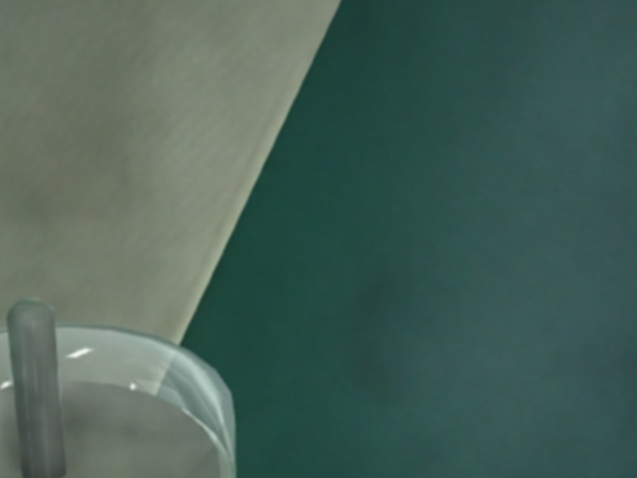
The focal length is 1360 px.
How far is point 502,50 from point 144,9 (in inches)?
1.62

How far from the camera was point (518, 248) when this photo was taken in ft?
0.58

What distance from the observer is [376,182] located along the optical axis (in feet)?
0.56

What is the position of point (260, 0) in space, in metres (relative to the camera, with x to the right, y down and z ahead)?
(-0.007, -0.027, 0.154)

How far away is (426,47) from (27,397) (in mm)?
99

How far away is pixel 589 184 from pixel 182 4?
0.183ft

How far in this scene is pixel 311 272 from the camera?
0.18m

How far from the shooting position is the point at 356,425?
199 millimetres

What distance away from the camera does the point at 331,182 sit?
6.75 inches

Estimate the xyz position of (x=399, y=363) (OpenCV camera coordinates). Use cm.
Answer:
(1.1, 1.7, 19.1)

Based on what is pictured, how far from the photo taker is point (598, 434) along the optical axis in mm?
201

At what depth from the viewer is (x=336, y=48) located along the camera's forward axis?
0.523 ft

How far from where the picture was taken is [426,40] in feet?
0.52

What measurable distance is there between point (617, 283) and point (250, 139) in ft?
0.18

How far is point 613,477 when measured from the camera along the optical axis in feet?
0.68

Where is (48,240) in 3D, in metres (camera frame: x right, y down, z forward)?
(-0.035, 0.000, 0.175)
